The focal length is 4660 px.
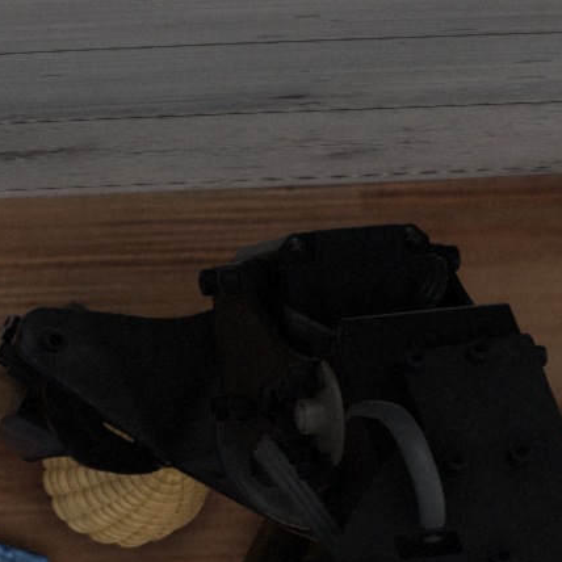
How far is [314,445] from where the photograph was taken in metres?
0.811

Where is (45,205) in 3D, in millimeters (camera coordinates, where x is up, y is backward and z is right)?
(16, -987, -50)

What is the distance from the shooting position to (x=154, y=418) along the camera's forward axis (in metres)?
0.907

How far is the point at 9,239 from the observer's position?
38.74 inches

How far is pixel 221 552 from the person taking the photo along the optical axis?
99.1 cm

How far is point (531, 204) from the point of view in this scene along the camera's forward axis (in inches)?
40.26

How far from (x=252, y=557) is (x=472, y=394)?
0.602 feet

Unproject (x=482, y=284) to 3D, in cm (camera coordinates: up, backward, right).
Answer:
(-0.1, -101.7, 4.4)

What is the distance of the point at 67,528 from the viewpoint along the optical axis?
3.218 feet

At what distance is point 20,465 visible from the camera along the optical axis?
3.213ft

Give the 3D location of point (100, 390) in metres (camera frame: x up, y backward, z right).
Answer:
(-0.021, -0.904, -0.035)

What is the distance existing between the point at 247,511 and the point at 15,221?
0.079 metres

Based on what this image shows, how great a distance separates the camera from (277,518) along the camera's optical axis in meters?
0.868

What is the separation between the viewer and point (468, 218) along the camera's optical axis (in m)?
1.017
